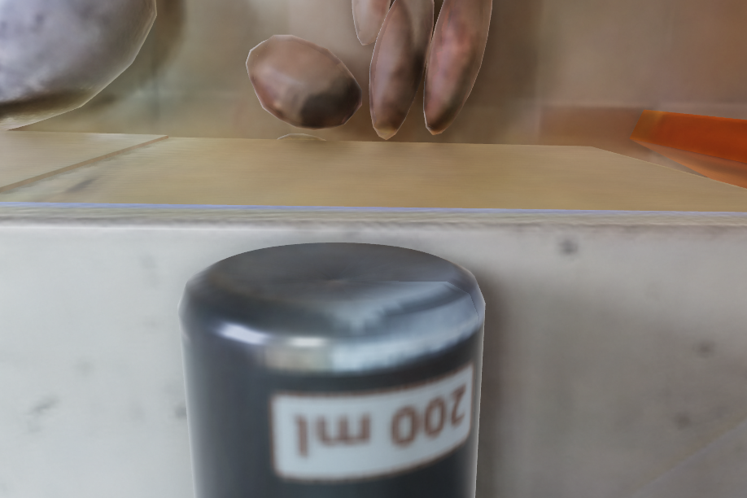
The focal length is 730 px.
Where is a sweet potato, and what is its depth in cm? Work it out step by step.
Position in the image: (281, 67)
Endpoints: (257, 45), (346, 122)
Span in pixels = sqrt((346 - 257)**2 + (122 - 45)**2) = 118 px
Real span ~ 12.5 cm
Distance = focal length * real span / span in pixels = 730 * 12.5 / 118 = 77.3 cm
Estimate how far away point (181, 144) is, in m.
0.717
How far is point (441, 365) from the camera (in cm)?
10.5
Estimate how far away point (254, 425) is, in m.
0.103
